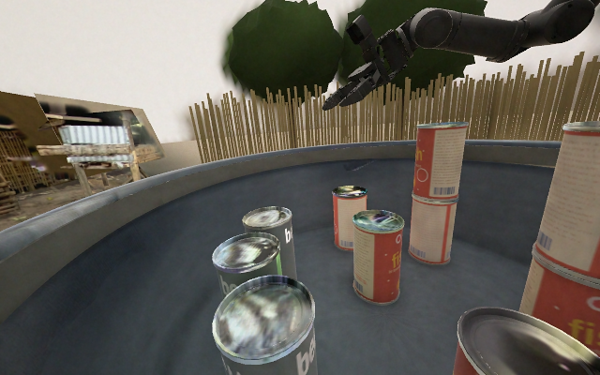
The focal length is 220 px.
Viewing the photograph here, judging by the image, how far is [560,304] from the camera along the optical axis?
142 millimetres

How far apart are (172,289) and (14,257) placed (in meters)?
0.132

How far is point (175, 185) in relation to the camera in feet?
0.839

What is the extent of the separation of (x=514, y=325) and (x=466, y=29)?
643 mm

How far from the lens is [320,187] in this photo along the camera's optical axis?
0.405m

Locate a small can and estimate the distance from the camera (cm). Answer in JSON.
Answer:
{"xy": [429, 161], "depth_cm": 25.4}

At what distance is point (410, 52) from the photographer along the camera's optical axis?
1.834ft

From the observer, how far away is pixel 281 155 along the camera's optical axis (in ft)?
1.252

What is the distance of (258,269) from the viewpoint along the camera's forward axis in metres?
0.150

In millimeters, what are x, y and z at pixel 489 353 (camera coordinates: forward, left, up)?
(99, -86, -75)

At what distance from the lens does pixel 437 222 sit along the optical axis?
0.267 m

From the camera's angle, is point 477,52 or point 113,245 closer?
point 113,245

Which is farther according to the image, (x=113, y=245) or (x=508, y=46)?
(x=508, y=46)

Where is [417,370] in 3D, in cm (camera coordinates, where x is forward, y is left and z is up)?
(17.0, -9.1, -14.2)

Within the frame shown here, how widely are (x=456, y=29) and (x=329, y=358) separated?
68.8 cm

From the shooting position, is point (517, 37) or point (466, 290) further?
point (517, 37)

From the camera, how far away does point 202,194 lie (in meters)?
0.284

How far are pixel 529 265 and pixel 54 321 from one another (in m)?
0.436
